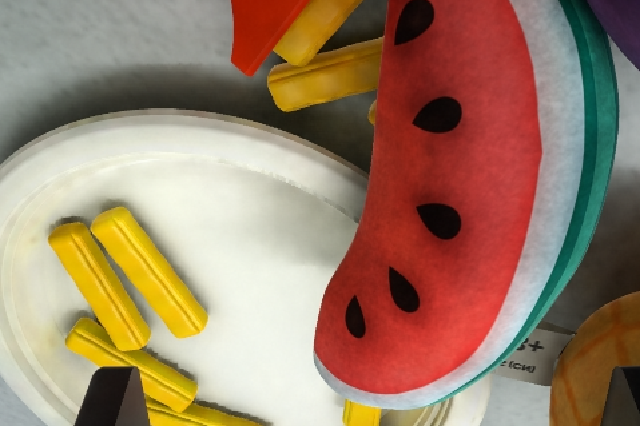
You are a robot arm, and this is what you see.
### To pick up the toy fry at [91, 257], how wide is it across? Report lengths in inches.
0.5

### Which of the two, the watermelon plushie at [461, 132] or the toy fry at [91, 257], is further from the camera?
toy fry

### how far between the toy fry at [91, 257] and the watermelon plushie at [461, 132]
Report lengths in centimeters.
14.7

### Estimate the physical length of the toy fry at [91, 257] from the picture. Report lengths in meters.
0.053

